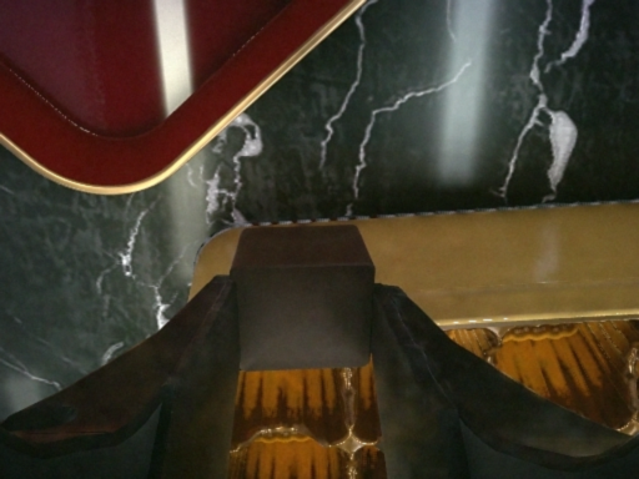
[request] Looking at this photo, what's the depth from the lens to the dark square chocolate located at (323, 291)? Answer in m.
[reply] 0.143 meters
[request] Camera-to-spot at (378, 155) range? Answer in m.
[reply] 0.234 meters
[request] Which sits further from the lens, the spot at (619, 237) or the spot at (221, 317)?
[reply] the spot at (619, 237)
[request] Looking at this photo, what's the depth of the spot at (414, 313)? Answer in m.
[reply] 0.126 meters
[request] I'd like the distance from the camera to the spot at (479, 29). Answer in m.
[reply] 0.214 meters
